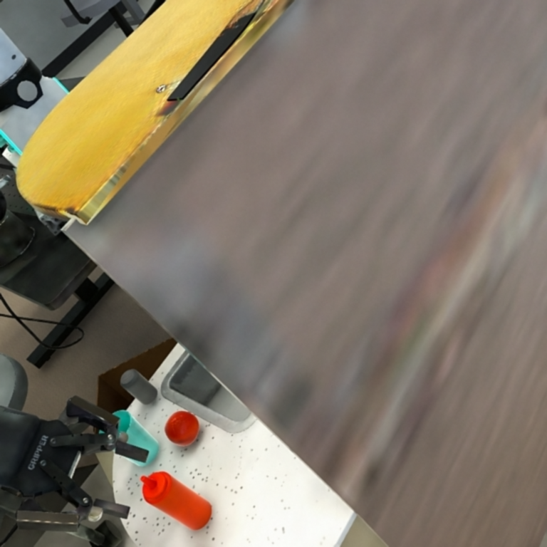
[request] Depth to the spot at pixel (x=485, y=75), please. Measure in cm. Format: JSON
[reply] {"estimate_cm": 62.7}
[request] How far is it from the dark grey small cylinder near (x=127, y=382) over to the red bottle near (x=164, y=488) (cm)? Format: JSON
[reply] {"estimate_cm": 22.2}
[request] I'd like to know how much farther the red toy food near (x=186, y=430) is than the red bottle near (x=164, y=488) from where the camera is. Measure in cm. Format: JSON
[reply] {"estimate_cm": 12.8}
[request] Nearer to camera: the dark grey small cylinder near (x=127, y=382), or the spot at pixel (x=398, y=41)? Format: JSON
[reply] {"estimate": "spot at pixel (x=398, y=41)"}
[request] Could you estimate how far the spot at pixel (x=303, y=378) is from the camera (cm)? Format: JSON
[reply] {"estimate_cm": 50.0}
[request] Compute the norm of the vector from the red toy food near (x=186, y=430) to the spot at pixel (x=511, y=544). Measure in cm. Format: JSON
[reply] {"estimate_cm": 53.9}
